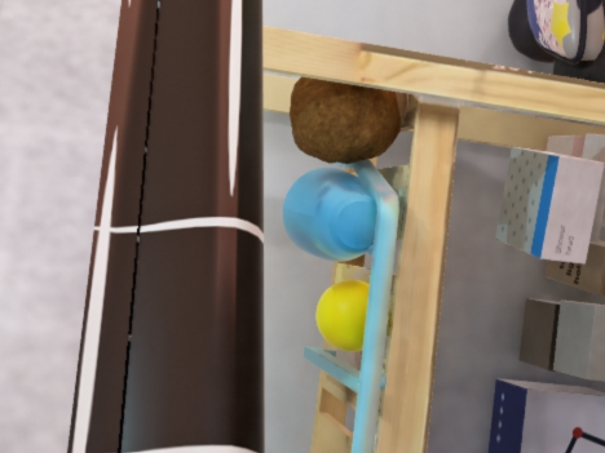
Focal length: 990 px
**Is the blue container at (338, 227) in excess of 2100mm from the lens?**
No.

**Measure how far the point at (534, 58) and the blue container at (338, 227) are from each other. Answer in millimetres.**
Roughly 516mm.

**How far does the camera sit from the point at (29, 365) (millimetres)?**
Roughly 162mm.

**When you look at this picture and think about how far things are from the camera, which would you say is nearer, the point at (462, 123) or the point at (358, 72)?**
The point at (358, 72).

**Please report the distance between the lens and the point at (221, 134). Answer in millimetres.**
Roughly 190mm.

